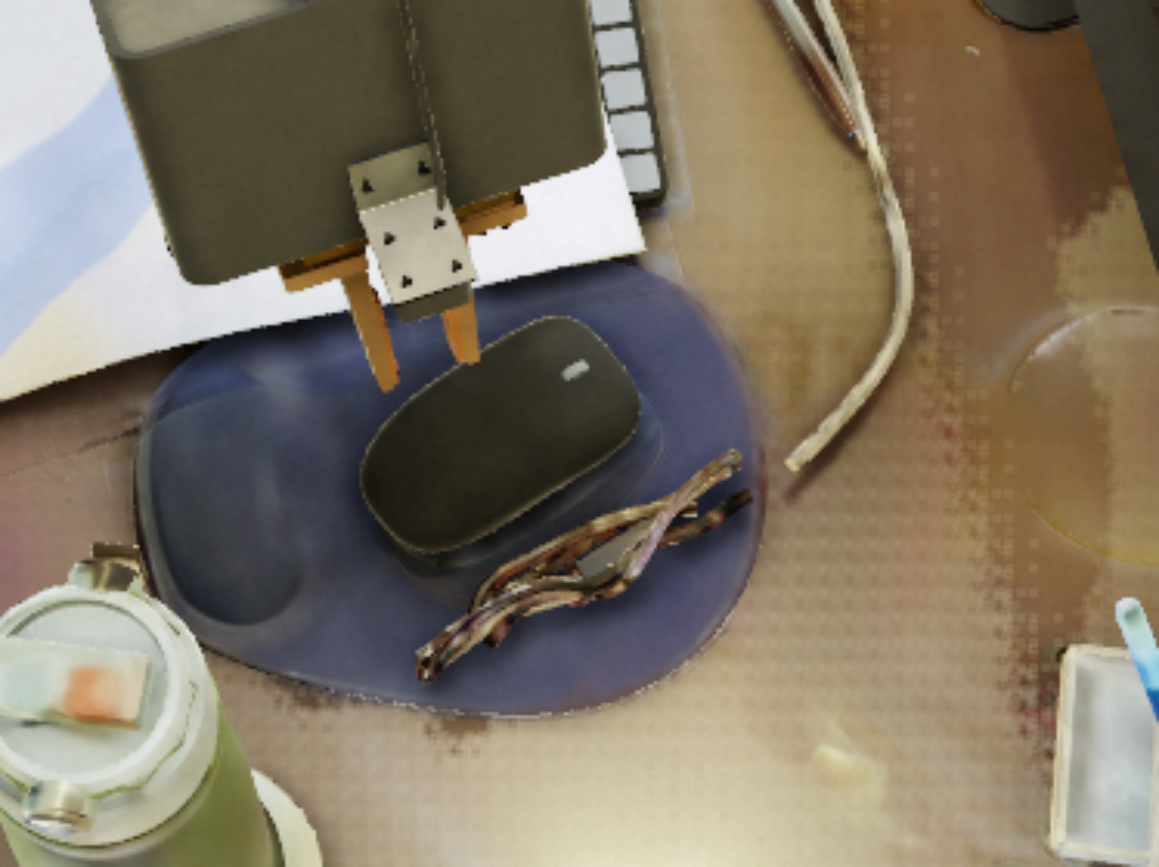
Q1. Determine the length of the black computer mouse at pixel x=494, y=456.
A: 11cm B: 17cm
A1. A: 11cm

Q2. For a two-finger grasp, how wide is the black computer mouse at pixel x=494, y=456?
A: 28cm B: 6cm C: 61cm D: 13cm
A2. B: 6cm

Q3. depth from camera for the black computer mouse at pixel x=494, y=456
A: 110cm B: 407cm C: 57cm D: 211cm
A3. A: 110cm

